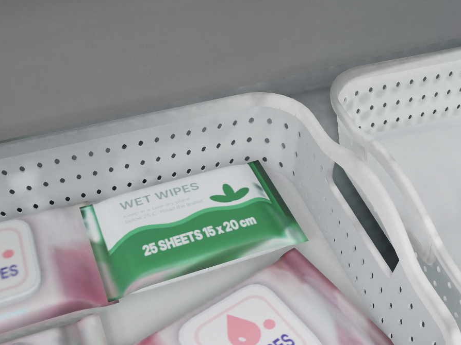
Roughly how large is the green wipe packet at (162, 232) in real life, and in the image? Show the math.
True size ~ 14.1 cm
Edges: (93, 254), (281, 197)
Size in pixels = sqrt((281 - 93)**2 + (254 - 197)**2) = 196 px
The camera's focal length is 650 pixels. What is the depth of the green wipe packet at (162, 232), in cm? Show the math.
Distance from the camera = focal length * true size / size in pixels = 650 * 14.1 / 196 = 46.8 cm
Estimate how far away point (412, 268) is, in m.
0.361
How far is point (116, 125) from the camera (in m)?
0.457
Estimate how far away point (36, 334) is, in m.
0.385
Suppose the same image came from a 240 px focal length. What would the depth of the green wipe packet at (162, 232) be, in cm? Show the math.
Distance from the camera = focal length * true size / size in pixels = 240 * 14.1 / 196 = 17.3 cm
